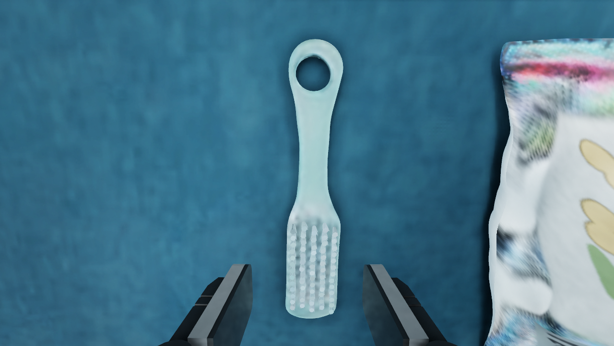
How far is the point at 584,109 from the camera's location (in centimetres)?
9.5

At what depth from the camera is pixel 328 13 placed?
0.117 meters

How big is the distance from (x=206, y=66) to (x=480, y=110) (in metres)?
0.155

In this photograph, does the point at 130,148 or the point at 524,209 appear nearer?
the point at 524,209

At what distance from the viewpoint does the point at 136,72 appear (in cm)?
12.2

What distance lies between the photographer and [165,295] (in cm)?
14.3

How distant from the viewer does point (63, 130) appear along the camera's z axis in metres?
0.127

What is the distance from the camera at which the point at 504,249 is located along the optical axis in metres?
0.118

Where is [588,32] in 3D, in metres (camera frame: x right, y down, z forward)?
(0.151, -0.075, 0.119)

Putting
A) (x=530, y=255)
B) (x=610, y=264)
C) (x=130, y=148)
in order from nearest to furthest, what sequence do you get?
(x=610, y=264) < (x=530, y=255) < (x=130, y=148)

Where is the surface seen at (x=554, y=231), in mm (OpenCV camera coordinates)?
(108, 26, 97)

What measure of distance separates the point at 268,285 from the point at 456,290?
0.121 metres

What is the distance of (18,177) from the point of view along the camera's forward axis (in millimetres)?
131

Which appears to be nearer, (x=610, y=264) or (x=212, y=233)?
(x=610, y=264)

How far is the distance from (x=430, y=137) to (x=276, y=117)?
89 mm

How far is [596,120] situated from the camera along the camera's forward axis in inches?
3.63

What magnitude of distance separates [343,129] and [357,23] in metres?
0.055
